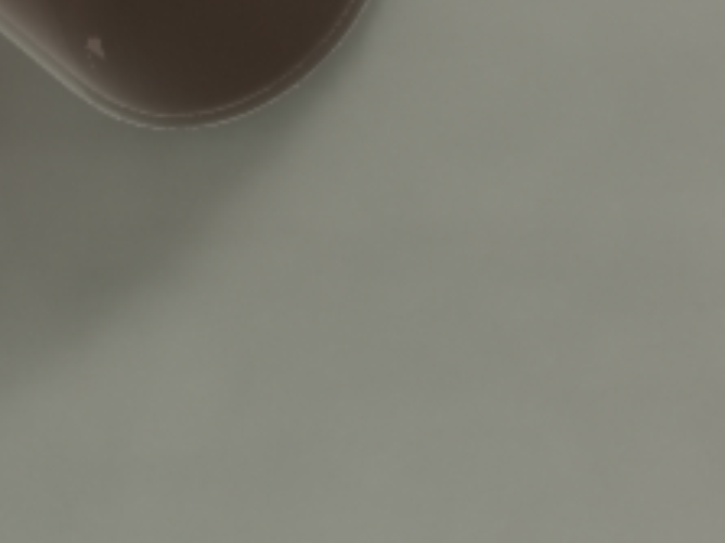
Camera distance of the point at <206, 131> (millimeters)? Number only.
537
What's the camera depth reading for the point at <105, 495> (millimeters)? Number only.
513
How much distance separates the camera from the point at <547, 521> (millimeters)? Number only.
475
